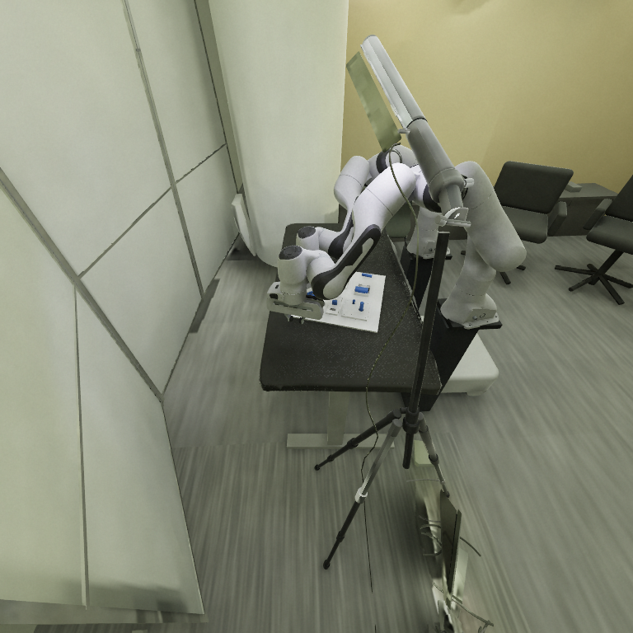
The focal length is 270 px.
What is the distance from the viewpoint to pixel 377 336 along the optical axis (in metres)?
1.08

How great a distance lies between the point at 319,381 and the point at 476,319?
2.200 ft

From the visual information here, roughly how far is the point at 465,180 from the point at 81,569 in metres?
0.97

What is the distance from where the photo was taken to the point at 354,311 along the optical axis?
1.16 metres

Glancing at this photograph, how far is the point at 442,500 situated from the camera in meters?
1.29

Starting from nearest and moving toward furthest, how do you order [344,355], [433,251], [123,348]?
[344,355], [123,348], [433,251]

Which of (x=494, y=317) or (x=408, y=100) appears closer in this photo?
(x=408, y=100)

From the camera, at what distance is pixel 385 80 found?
0.62 m

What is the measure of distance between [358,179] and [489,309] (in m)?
0.72

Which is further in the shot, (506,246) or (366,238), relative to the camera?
(506,246)

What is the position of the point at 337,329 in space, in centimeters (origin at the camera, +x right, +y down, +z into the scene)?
(8.5, 5.2, 111.6)

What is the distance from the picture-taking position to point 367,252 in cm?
77.1

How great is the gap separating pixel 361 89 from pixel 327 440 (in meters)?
1.43

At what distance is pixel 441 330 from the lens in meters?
1.16

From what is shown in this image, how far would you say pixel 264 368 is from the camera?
3.217 feet

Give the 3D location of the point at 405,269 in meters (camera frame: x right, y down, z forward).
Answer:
(0.504, -0.267, 1.548)

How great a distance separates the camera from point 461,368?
159.4 centimetres

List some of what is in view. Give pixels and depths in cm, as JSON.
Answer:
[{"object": "light stand", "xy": [429, 161], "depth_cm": 50.2}, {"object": "dark flat plate", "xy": [452, 540], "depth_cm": 118.7}, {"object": "swivel chair", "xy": [522, 231], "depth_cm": 217.5}]
